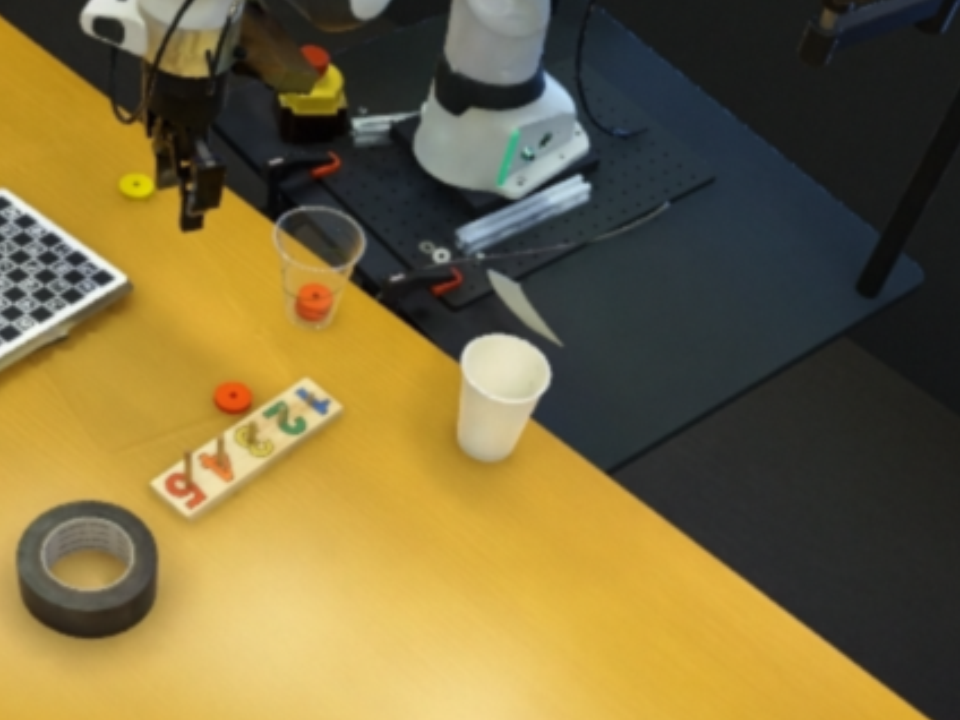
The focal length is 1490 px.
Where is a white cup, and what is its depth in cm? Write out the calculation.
Position in the image: (490, 408)
Edge pixels: (500, 459), (508, 335)
Span in pixels = sqrt((508 - 500)**2 + (459 - 335)**2) = 124 px
Physical span ~ 12.6 cm
Depth = focal length * physical span / span in pixels = 1490 * 12.6 / 124 = 151.4 cm
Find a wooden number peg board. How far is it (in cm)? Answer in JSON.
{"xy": [216, 467], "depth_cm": 143.7}
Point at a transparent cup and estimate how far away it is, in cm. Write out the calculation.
Position in the image: (318, 277)
Edge pixels: (285, 312), (333, 208)
Span in pixels = sqrt((333 - 285)**2 + (312 - 208)**2) = 115 px
Physical span ~ 12.0 cm
Depth = focal length * physical span / span in pixels = 1490 * 12.0 / 115 = 155.5 cm
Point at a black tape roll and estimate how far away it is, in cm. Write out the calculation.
Position in the image: (103, 607)
Edge pixels: (16, 569), (157, 569)
Span in pixels = 157 - 16 = 141 px
Physical span ~ 11.9 cm
Depth = focal length * physical span / span in pixels = 1490 * 11.9 / 141 = 125.8 cm
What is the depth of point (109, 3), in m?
1.27
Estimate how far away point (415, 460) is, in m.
1.50
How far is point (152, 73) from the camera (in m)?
1.18
